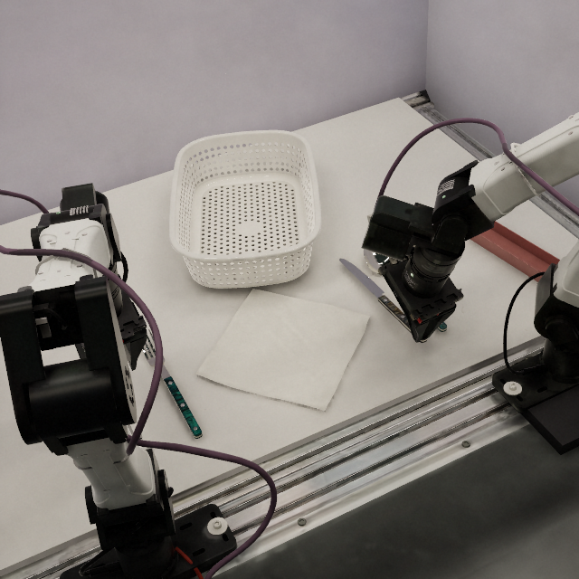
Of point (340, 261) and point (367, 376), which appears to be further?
point (340, 261)

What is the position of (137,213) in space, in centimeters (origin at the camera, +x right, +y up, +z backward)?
(-27.6, 13.9, -158.2)

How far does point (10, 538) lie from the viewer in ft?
3.551

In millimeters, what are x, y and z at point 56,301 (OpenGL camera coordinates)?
(-196, -10, -732)

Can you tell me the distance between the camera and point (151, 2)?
1.482 meters

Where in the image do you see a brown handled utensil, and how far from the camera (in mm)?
(370, 287), 1359 mm

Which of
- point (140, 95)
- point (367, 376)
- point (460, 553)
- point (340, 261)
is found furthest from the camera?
point (140, 95)

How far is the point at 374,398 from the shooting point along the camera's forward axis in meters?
1.212

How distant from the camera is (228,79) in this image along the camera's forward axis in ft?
5.369

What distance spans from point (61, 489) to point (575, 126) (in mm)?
771

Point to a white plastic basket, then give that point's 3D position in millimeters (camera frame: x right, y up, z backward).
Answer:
(191, 206), at (-175, 147, -1553)

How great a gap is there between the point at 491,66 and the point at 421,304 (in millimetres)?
664

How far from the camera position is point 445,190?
1056 millimetres

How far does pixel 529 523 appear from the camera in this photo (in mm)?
1044

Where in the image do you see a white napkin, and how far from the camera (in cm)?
[312, 365], 126.5 cm

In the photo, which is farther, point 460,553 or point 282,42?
point 282,42

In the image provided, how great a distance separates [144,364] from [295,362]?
22.5cm

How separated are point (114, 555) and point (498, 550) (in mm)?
450

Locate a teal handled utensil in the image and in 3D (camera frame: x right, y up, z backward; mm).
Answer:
(175,393), at (-160, -146, -1229)

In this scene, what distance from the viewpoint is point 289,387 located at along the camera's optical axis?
123.5cm

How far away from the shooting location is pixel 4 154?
1.519 metres
